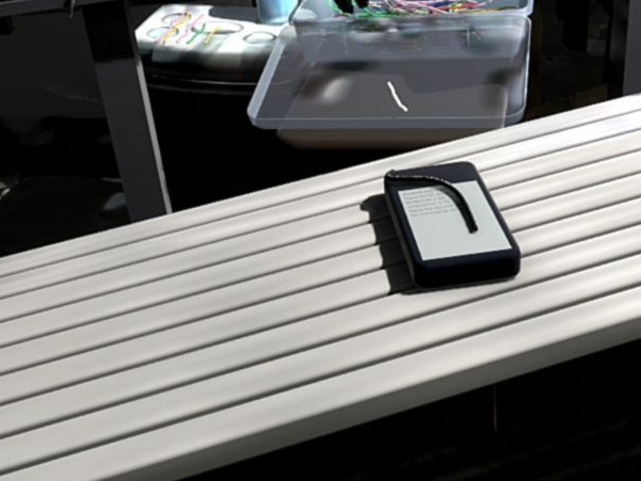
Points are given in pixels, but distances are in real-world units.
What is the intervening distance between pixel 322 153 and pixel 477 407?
35.2cm

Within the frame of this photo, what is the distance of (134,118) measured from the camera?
0.972 m

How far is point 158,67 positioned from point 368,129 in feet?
1.485

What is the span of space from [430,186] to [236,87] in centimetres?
60.6

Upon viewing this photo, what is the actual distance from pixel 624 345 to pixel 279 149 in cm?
52.4

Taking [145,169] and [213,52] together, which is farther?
[213,52]

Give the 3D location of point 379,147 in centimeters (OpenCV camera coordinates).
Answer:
(5.8, -9.2, 93.3)

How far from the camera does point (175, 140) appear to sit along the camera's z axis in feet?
4.474

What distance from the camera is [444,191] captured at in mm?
720

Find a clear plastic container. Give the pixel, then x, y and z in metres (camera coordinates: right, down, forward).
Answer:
(422, 53), at (0.110, -0.201, 1.023)

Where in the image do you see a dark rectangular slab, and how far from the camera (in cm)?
[470,231], 66.7 cm

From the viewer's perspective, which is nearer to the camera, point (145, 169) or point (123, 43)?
point (123, 43)

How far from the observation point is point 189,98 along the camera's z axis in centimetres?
130.4

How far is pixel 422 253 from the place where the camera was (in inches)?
25.58

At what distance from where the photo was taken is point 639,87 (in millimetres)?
1015

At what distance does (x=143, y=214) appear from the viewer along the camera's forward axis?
1.032 metres

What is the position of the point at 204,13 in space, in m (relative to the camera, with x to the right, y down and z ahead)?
(-0.176, -0.346, 1.417)

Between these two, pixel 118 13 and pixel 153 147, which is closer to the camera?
pixel 118 13

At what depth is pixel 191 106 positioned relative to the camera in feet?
4.334
